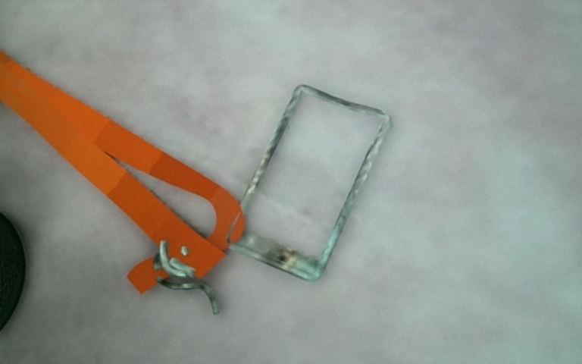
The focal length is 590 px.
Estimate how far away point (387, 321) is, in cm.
27.5
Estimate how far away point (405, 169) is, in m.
0.300
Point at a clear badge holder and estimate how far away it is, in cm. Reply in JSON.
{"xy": [325, 155], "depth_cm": 30.4}
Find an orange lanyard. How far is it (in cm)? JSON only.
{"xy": [87, 144], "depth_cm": 31.4}
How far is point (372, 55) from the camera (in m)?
0.324
